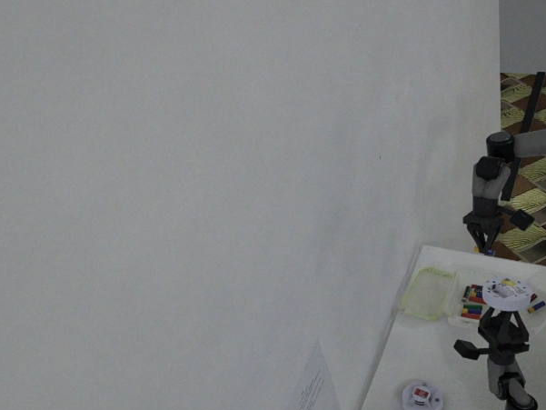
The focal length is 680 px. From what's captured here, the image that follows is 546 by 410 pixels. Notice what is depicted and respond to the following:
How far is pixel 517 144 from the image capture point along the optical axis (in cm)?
155.9

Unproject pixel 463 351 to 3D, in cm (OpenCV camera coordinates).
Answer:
(40.2, 30.9, 144.2)

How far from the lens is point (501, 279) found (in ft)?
4.814

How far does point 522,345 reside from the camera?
4.780 ft

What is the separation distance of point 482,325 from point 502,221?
0.850 feet

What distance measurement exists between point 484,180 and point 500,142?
93 mm

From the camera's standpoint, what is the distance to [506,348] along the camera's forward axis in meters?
1.449

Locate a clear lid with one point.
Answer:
(429,293)

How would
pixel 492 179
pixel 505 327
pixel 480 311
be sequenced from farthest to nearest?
pixel 480 311 → pixel 492 179 → pixel 505 327

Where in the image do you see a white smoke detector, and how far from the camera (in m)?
[517,298], 1.395 m

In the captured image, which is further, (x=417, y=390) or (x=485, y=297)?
(x=417, y=390)

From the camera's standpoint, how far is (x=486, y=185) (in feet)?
5.101

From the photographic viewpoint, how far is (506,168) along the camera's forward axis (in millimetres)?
1542

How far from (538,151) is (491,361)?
1.583ft

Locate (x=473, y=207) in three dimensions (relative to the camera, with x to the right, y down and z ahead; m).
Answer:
(0.463, 0.006, 1.580)

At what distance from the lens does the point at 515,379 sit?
147.6 centimetres

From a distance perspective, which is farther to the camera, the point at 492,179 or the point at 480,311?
the point at 480,311

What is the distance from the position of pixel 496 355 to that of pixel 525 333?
0.273ft

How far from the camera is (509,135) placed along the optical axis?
1570mm
